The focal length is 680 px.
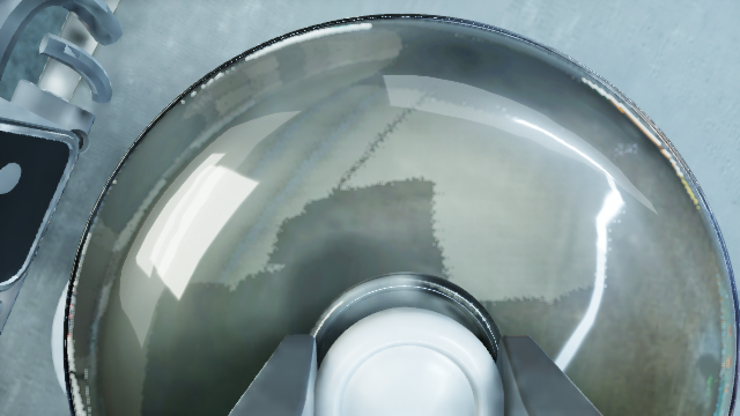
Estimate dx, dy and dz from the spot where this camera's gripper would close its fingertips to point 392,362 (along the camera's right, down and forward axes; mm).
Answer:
(-1, -2, -8)

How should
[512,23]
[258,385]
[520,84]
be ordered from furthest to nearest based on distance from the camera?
[512,23]
[520,84]
[258,385]

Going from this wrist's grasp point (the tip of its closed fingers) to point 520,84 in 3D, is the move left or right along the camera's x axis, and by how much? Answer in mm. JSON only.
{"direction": "right", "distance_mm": 19}

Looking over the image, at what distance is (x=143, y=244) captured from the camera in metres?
0.107

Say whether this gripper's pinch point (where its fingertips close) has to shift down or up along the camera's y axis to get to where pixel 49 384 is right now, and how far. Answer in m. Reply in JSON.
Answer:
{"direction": "down", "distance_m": 0.030}

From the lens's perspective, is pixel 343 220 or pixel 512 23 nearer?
pixel 343 220

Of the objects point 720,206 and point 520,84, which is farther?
point 720,206

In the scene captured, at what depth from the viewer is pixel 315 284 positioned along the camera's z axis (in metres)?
0.106

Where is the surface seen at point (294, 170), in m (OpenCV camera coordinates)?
(-0.012, -0.006, 0.104)

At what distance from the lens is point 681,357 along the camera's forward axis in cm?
10.9

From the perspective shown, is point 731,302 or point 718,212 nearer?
point 731,302

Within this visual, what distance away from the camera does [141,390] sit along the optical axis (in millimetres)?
109

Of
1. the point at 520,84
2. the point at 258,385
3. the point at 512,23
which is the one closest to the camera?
the point at 258,385

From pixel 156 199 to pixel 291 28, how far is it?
0.100 metres

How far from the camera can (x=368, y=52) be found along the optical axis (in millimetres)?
106

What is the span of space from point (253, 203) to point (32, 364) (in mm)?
136

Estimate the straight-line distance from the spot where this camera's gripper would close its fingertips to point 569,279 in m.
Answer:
0.030

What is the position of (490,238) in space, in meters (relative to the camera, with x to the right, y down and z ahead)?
(0.019, 0.005, 0.105)

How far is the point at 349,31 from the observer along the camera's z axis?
0.109 meters

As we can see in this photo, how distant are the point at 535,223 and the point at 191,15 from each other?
12.9cm

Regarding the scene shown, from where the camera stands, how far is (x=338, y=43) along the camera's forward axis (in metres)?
0.108

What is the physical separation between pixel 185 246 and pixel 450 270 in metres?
0.041

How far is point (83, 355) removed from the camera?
0.368ft

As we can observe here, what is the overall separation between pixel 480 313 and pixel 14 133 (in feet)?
0.390

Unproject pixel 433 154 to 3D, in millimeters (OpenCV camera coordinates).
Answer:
(10, -8, 104)

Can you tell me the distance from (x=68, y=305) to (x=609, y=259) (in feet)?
0.293

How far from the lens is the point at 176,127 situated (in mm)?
110
